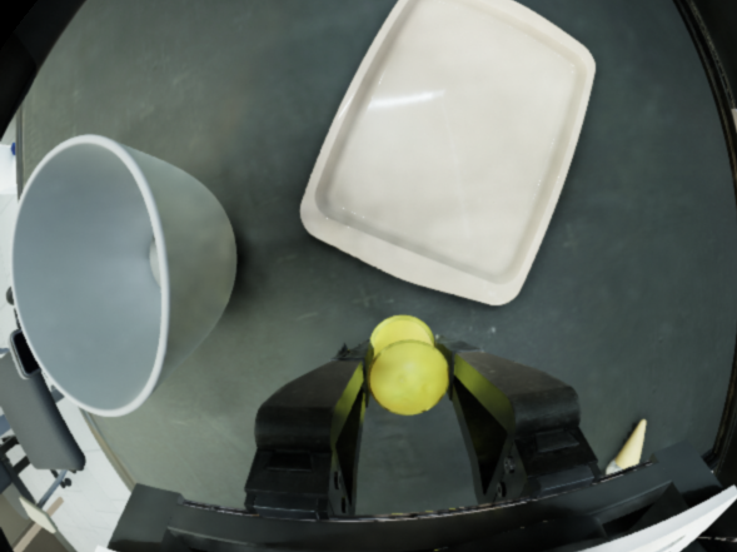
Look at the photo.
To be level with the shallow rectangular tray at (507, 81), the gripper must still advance 101 millimeters.
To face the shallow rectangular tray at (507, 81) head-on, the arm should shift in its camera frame up.
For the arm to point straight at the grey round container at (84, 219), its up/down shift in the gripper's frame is 73 millimeters up.
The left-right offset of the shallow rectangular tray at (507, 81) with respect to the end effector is 78 millimeters to the right.
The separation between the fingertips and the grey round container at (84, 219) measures 202 millimeters.
